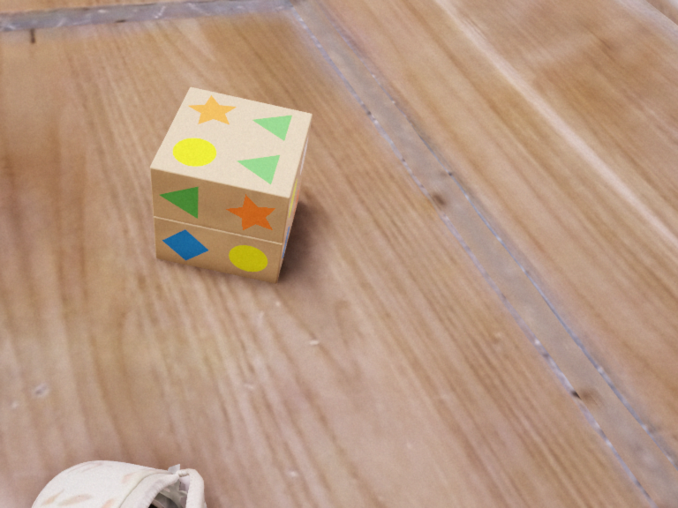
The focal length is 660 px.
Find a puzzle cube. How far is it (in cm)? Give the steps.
Position in the image: (229, 159)
Endpoints: (205, 268), (242, 98)
Span in pixels = sqrt((242 - 205)^2 + (268 - 98)^2) = 174 px
True span ≈ 6.9 cm
Depth = focal length * true span / span in pixels = 660 * 6.9 / 174 = 26.2 cm
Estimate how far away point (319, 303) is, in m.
0.27
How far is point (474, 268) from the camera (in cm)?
29.2
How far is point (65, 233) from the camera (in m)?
0.27
